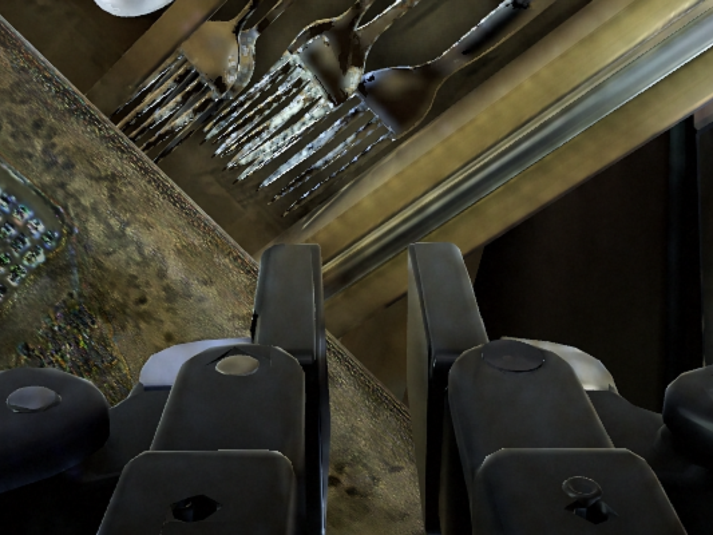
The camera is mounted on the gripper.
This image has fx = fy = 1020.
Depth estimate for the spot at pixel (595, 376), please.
107 mm
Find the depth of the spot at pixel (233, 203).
407 mm
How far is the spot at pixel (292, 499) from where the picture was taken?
70 mm
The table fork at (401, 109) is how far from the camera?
360 mm
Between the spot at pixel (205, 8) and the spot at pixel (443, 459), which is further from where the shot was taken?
the spot at pixel (205, 8)
